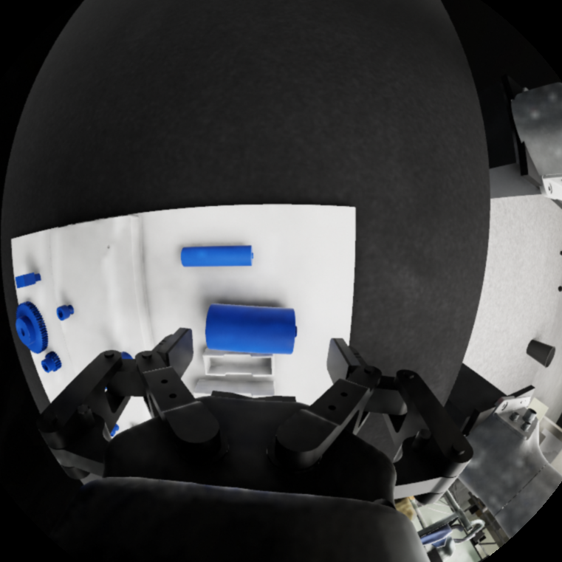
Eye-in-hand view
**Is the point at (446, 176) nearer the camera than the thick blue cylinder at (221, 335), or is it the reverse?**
the thick blue cylinder at (221, 335)

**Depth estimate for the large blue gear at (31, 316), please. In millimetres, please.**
158 mm

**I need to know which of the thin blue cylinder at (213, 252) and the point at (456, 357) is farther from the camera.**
the point at (456, 357)

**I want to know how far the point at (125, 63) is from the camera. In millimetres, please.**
133 mm

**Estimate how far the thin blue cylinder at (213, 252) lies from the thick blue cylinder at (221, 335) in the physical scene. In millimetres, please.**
55 mm

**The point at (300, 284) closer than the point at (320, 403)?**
no

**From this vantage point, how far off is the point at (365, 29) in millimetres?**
137 mm

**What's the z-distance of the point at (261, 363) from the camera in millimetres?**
186 mm

